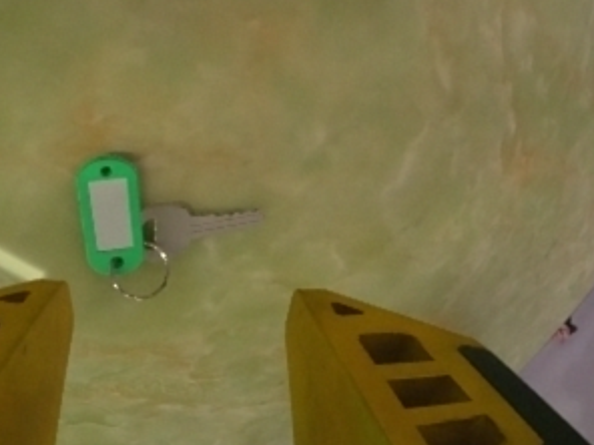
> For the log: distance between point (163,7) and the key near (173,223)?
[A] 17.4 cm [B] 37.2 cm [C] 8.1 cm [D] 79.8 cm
[C]
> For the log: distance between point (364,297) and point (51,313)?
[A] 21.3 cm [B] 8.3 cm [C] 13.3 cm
[A]
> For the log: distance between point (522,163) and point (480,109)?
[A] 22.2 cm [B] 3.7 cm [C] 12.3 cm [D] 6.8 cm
[D]
